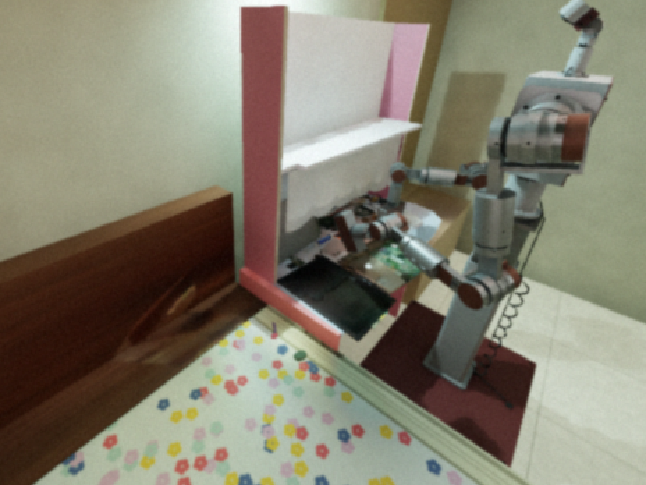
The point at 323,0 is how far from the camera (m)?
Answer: 1.26 metres
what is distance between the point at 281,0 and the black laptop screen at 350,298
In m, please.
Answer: 1.09 metres
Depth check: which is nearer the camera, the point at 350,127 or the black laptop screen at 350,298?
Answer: the black laptop screen at 350,298
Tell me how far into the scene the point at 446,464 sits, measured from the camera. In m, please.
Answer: 0.92 metres
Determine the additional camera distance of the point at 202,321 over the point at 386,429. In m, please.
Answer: 0.20 metres
